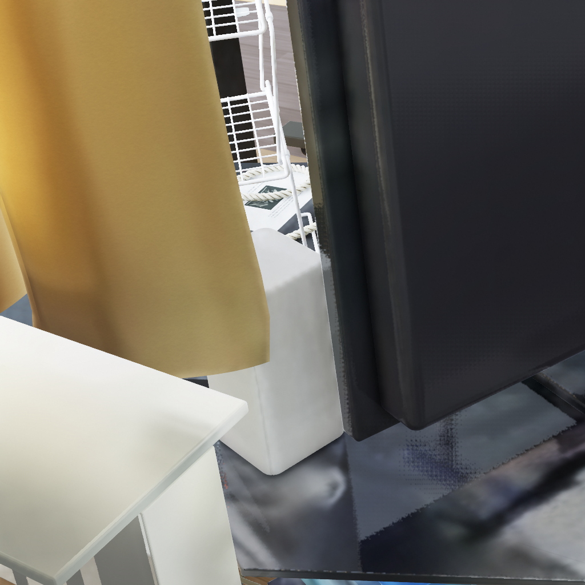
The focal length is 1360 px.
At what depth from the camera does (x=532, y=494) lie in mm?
1259

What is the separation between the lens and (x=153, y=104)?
107.9 centimetres

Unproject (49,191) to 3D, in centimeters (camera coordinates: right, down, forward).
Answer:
(-20.0, -8.3, 112.6)

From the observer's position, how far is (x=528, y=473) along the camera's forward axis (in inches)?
50.51

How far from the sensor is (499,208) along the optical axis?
1.144 meters

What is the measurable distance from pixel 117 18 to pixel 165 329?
0.281m

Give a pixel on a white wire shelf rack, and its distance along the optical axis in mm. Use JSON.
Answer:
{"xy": [285, 165], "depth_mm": 1633}

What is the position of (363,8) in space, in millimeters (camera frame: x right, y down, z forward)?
(53, -210, 1009)

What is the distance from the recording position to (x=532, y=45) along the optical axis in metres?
1.095

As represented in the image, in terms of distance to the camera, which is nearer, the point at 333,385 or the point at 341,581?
the point at 333,385

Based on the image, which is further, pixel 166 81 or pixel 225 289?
pixel 225 289

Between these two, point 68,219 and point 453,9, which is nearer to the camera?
point 453,9

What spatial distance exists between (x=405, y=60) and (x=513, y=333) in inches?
11.73

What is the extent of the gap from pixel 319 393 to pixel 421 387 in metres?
0.165

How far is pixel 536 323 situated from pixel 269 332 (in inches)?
9.46

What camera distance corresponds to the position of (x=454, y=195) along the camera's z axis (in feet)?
3.651

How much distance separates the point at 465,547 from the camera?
1.212m

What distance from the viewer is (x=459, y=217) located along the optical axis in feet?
3.690

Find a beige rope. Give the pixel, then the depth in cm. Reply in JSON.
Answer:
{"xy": [288, 193], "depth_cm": 197.5}
